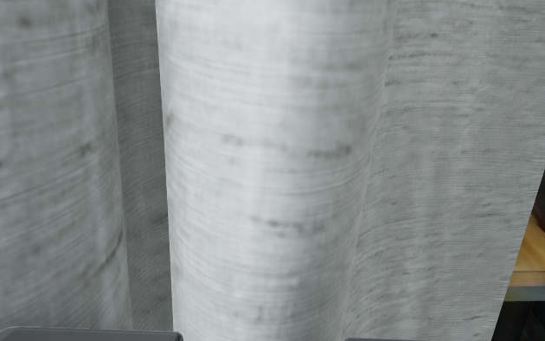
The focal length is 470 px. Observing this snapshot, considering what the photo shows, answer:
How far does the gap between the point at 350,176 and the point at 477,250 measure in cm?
19.6

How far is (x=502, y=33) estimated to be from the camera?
188 mm

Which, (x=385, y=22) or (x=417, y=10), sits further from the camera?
(x=417, y=10)

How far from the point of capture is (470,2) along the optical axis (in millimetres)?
182

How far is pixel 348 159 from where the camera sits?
6.9 cm

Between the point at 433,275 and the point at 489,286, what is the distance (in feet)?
0.105

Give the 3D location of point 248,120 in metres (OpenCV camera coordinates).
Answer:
(-0.003, -0.007, 0.063)

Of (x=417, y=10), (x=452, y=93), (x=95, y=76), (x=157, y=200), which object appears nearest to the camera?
(x=95, y=76)

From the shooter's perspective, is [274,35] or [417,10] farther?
[417,10]

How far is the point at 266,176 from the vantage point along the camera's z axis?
65mm

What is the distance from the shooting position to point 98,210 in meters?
0.087

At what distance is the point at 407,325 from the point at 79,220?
22.2 centimetres

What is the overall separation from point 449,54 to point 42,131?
16.6 centimetres

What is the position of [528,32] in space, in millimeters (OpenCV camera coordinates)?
(105, -56, 187)

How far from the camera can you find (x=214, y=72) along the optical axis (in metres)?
0.062

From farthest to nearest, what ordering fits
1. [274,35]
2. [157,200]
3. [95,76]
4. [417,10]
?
[417,10], [157,200], [95,76], [274,35]

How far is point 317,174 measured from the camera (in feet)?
0.217

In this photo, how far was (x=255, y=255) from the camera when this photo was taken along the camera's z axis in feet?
0.233

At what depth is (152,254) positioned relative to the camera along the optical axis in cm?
16.4

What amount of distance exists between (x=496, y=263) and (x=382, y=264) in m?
0.062

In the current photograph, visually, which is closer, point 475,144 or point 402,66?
point 402,66

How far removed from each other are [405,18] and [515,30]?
0.160 ft

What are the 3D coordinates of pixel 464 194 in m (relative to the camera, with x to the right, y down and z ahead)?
(0.092, 0.011, 0.223)
